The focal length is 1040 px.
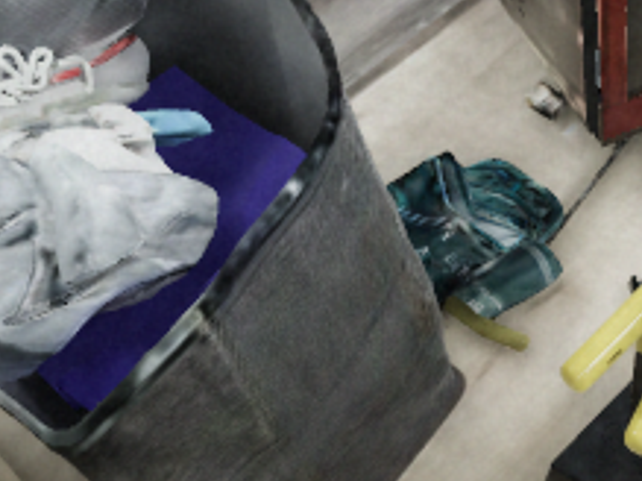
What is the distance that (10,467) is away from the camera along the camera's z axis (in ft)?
2.75

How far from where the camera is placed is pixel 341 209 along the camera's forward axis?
0.58m

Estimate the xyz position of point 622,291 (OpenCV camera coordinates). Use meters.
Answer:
(0.240, 0.041, 0.802)

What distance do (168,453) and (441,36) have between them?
58.2cm

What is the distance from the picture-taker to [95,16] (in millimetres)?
762

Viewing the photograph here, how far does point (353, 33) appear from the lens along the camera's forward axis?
2.27 meters

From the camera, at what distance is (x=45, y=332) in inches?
21.35

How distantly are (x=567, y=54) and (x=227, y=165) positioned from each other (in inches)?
11.95

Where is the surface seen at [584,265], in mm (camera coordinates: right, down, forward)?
(214, 20, 823)

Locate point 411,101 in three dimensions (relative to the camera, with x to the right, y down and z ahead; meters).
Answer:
(0.085, -0.128, 0.962)

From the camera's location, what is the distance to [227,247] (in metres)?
0.67

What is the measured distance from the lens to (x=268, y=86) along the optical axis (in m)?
0.78

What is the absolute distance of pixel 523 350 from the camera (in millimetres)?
787

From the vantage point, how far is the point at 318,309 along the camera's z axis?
1.913 ft
